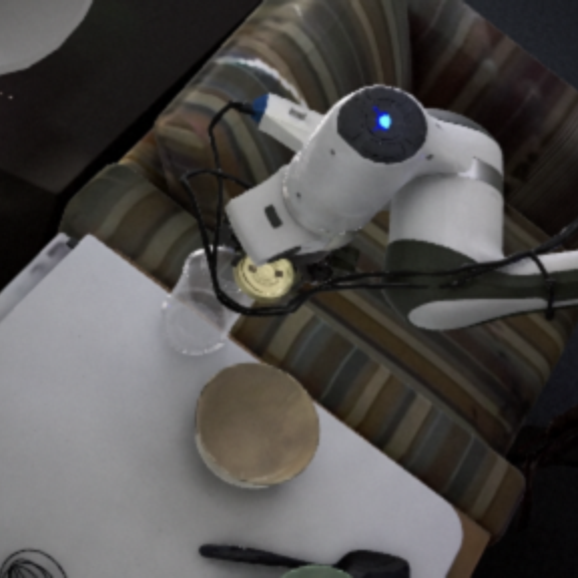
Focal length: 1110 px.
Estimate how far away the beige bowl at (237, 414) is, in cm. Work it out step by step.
Real size: about 14.4 cm
Opposite edges: (194, 425), (318, 425)
Apparent size = 318 - 194 = 124 px
Depth = focal length * real size / apparent size = 1110 * 14.4 / 124 = 128.9 cm
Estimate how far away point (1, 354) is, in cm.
127.1
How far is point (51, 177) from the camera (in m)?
1.60
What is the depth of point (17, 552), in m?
1.14
